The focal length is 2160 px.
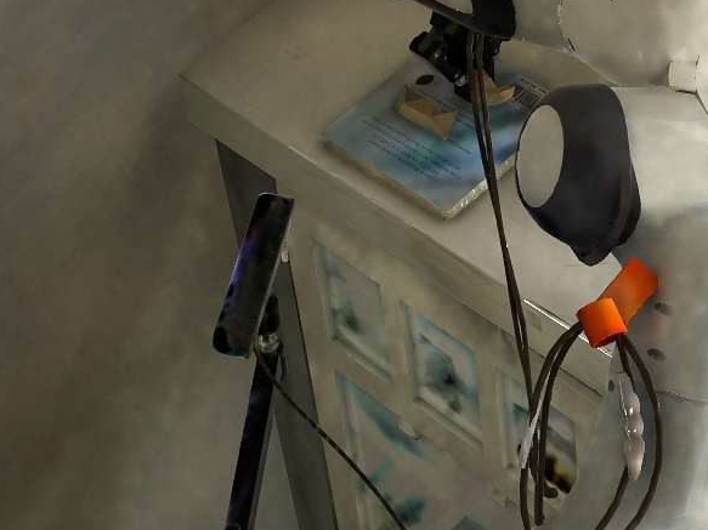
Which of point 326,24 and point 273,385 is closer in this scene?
point 273,385

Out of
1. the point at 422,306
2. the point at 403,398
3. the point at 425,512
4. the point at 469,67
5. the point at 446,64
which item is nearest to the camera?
the point at 469,67

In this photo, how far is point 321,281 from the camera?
2.23m

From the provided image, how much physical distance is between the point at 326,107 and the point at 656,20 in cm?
66.3

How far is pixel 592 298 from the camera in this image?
6.157 feet

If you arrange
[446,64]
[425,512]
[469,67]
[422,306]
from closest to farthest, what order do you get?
[469,67] → [446,64] → [422,306] → [425,512]

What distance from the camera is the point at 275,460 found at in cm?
259.0

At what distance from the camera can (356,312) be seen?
7.317ft

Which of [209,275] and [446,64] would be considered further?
[209,275]

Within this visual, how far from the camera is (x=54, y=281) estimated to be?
2125 millimetres

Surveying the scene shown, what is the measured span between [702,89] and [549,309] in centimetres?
45.6

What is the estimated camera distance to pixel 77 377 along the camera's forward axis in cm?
222.6

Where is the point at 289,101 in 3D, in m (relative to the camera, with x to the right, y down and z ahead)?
(-0.062, -0.157, 2.074)

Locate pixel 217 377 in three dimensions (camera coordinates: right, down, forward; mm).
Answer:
(-152, 126, 2417)

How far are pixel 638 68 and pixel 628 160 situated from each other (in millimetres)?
95

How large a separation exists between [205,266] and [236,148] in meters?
0.22

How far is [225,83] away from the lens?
209.9 centimetres

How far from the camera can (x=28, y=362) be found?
2.15 meters

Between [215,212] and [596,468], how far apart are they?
0.93m

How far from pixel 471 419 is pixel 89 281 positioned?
40.7 centimetres

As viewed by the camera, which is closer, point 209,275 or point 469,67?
point 469,67

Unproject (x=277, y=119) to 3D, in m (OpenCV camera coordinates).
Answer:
(-0.073, -0.139, 2.059)

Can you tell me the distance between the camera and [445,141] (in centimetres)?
199.8
